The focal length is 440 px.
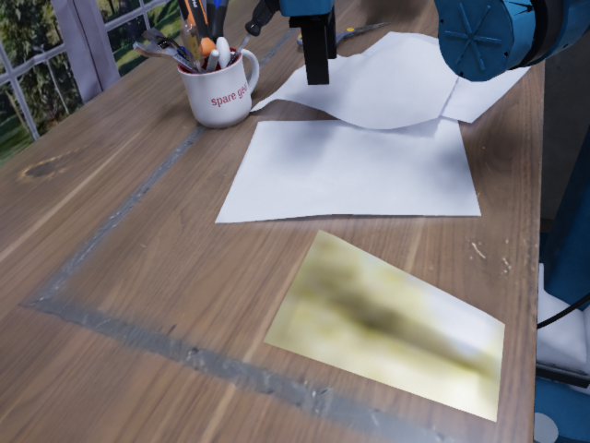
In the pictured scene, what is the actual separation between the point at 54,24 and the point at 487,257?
2.359 ft

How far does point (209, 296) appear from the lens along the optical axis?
16.77 inches

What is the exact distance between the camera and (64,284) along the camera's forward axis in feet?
1.525

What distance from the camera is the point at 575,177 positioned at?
780mm

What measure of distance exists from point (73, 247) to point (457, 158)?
1.537 ft

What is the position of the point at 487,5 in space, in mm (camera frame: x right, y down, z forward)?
(144, -161, 325)

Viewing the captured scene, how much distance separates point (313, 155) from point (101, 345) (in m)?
0.331

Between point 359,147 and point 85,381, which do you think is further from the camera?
point 359,147

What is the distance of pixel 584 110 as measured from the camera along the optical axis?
1.309 m

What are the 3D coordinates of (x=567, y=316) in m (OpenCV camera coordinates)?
(0.532, 0.185, 0.850)

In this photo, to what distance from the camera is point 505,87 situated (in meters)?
0.633

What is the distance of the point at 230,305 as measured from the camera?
0.415 m

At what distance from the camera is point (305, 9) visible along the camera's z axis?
389 millimetres

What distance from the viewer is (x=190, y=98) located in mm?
640

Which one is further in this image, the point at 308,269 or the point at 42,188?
the point at 42,188

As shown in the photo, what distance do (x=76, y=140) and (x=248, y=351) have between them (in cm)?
50.3

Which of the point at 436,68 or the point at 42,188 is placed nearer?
the point at 42,188
